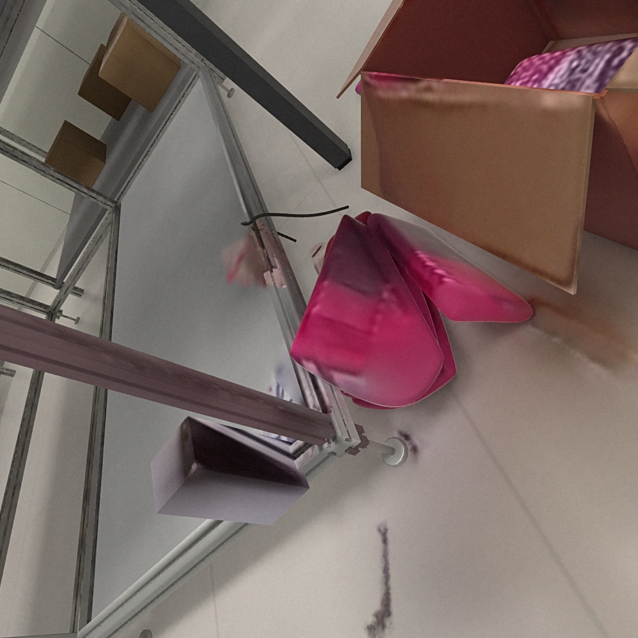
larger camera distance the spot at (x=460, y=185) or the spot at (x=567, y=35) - The spot at (x=567, y=35).
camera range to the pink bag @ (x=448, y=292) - 0.551 meters.
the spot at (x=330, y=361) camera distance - 0.590 meters.
